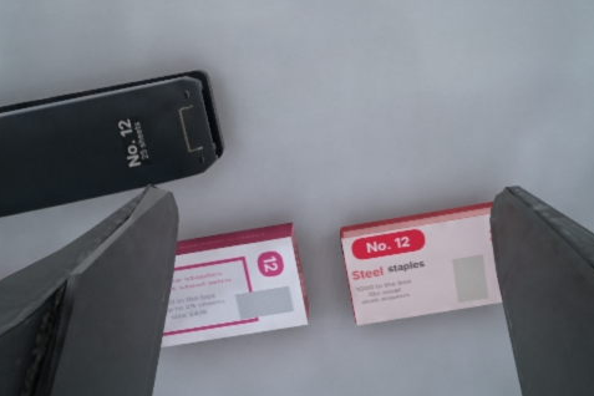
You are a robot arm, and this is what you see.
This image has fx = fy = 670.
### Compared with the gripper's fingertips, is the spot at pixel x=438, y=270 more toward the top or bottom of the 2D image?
Bottom

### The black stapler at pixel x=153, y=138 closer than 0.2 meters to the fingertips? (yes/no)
Yes

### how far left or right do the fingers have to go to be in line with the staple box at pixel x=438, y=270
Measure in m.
right: 0.043

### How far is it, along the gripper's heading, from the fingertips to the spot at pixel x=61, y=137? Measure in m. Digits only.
0.048

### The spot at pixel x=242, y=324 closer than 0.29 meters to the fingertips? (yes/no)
Yes

